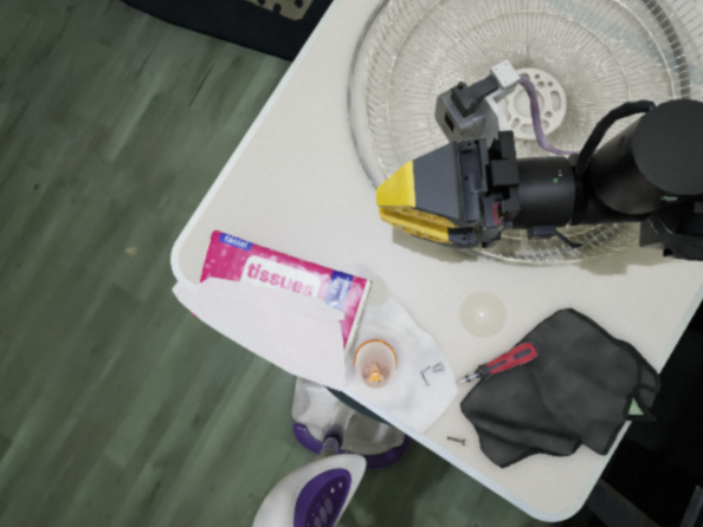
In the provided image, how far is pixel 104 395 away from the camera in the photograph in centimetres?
115.0

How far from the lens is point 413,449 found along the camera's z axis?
1.11 metres

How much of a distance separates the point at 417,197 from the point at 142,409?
1.09 meters

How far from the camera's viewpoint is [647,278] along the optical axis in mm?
580

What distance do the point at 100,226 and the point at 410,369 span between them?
0.98 metres

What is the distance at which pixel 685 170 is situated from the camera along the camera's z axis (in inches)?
10.00

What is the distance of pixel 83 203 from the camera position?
1.18 m

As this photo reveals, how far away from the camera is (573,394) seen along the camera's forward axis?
1.848 feet

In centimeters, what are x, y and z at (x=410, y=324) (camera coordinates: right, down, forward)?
(7.5, 7.8, 58.3)

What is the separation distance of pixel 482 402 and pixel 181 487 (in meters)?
0.89

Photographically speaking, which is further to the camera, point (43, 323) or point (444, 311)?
point (43, 323)

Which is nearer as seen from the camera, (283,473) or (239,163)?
(239,163)

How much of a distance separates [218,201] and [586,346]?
0.51 metres

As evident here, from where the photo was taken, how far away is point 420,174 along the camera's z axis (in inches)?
12.74

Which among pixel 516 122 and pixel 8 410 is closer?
pixel 516 122

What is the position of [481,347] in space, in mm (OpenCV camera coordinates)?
(167, 109, 584)

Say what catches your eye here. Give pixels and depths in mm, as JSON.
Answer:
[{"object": "protruding tissue sheet", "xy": [289, 325], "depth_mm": 497}, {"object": "pink tissue pack", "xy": [226, 261], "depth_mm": 525}, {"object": "white sheet", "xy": [425, 404], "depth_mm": 582}]

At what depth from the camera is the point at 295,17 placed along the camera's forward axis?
1.16 metres
